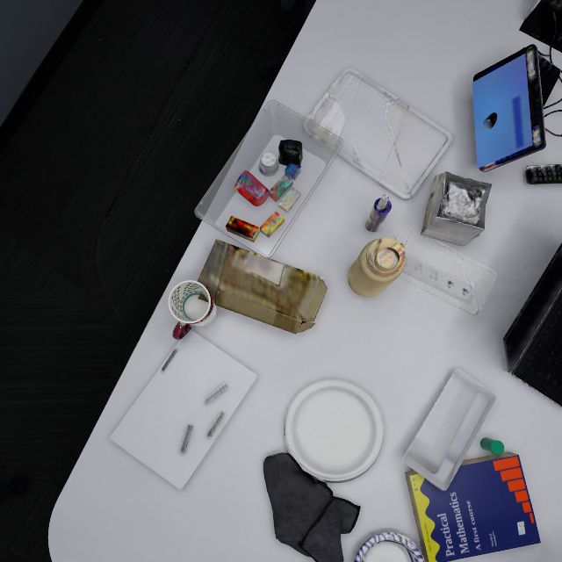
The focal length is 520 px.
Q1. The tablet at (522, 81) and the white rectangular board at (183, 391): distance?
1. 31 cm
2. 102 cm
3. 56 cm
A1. 2.

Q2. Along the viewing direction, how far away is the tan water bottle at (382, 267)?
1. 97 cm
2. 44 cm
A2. 1.

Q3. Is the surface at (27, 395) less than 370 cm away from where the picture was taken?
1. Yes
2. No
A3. 1.

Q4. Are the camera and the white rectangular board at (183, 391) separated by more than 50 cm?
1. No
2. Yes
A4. 2.

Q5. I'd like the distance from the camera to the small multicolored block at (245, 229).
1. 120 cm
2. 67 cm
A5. 1.

